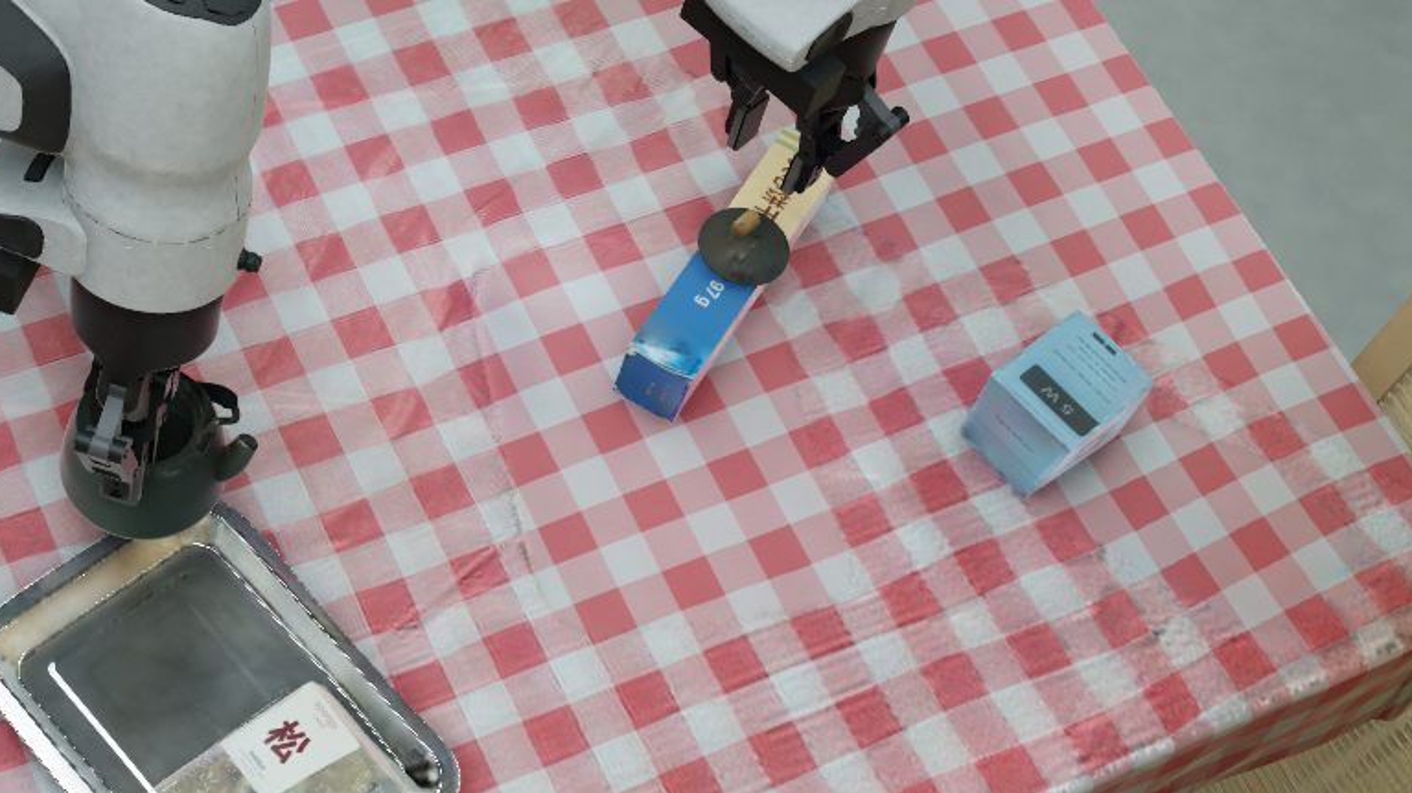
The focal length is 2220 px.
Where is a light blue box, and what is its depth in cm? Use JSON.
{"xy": [1085, 376], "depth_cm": 137.8}
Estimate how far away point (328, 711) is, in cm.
121.6
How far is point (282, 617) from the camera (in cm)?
129.6
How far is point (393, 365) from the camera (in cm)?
138.8
